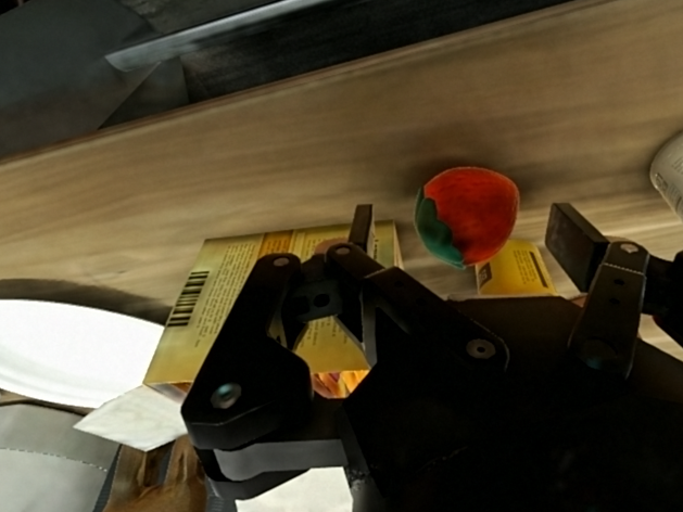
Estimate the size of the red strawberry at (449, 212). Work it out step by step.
Physical size: about 4.3 cm
Edges: (416, 204), (513, 229)
Size in the image = sqrt((513 - 416)^2 + (229 - 204)^2) = 100 px
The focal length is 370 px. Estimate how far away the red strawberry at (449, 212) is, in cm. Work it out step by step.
Distance from the camera = focal length * physical size / size in the image = 370 * 4.3 / 100 = 15.9 cm
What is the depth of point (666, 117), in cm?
15.8
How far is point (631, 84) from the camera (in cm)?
14.7
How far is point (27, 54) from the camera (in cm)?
78.8
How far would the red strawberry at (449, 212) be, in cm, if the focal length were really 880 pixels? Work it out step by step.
Distance from the camera = focal length * physical size / size in the image = 880 * 4.3 / 100 = 37.8 cm
